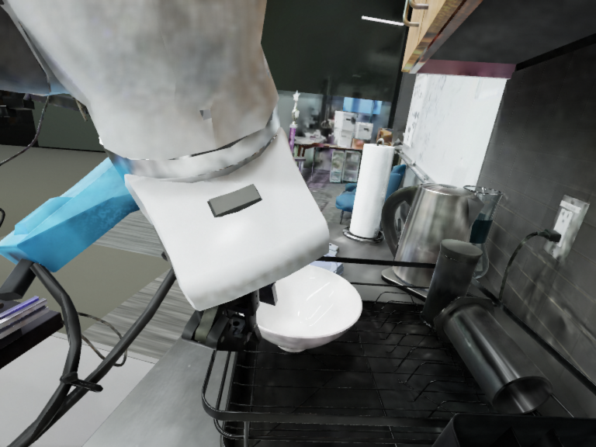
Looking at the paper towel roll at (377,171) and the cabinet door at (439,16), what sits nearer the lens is the cabinet door.
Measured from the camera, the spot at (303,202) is 130 millimeters away.
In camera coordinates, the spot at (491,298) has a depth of 469 millimeters.
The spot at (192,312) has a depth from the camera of 1904 millimeters.
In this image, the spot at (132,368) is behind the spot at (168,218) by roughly 1347 millimeters.
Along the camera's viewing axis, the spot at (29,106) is 694 millimeters out.
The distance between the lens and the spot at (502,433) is 262 millimeters.
